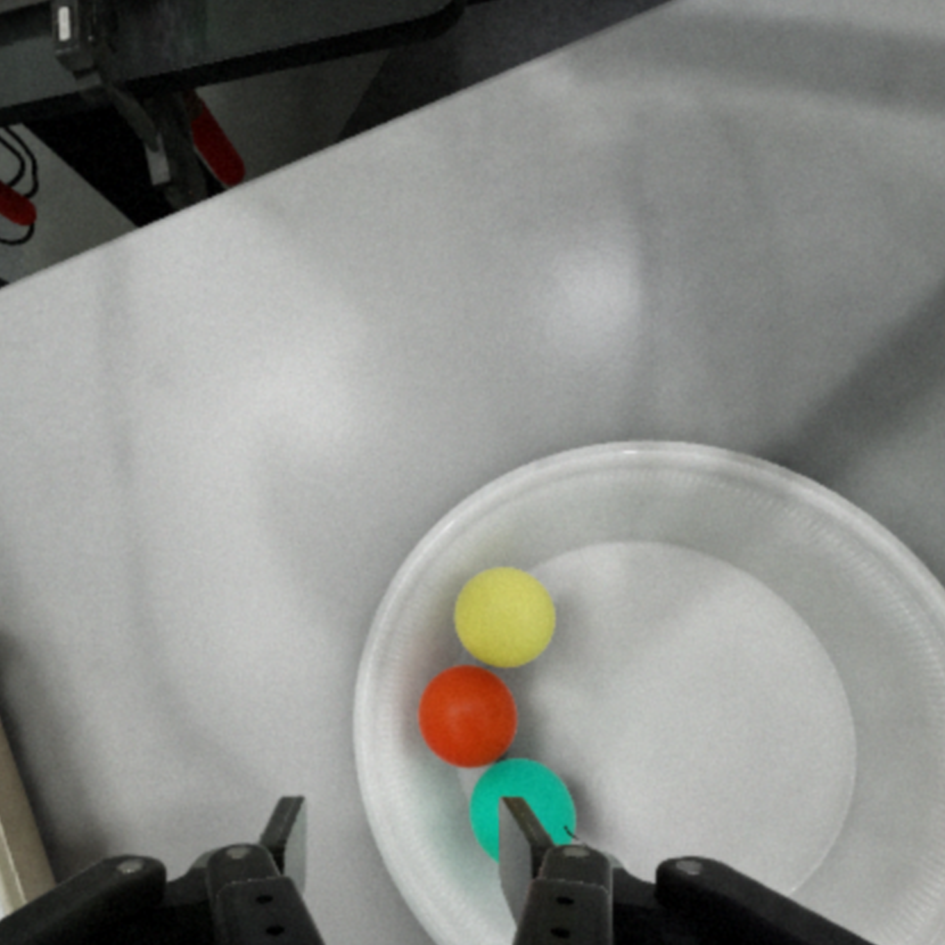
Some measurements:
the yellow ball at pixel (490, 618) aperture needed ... 4 cm
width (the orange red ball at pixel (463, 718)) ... 4 cm
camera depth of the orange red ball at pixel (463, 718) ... 24 cm
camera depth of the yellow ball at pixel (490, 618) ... 24 cm
